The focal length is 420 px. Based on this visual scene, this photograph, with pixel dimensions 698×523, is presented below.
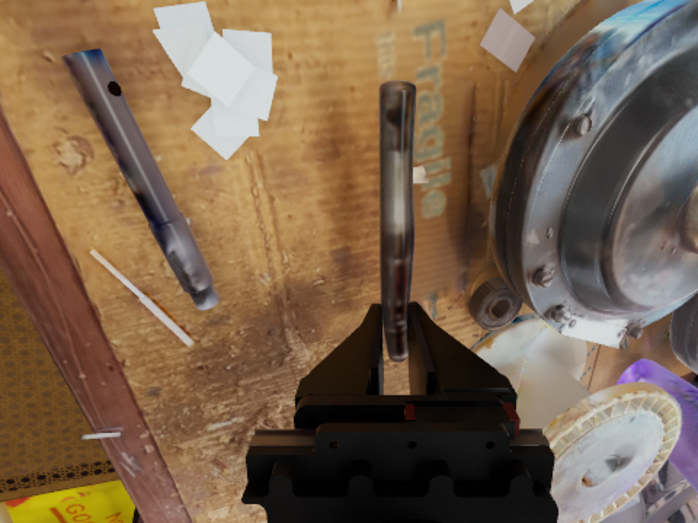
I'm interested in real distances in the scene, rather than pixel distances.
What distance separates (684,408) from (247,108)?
36.3 cm

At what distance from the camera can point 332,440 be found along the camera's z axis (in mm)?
107

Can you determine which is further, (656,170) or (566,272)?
(566,272)

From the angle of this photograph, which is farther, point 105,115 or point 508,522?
point 105,115

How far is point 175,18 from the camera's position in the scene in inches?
6.59

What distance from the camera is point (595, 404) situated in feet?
0.71

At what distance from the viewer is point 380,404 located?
116mm

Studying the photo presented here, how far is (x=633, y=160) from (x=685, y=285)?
0.10 m

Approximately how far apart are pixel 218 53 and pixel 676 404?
30.9cm

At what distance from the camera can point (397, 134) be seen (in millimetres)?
154

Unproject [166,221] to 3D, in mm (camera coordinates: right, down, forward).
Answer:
(-79, -17, 188)

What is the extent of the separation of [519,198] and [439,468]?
0.13 metres

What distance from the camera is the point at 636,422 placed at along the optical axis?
233 mm

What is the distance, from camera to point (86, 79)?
159 millimetres

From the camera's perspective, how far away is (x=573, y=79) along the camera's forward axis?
172 millimetres

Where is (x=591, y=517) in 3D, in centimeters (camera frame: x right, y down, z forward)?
(16.9, 17.8, 27.8)

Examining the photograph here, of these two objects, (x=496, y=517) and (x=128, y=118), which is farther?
(x=128, y=118)

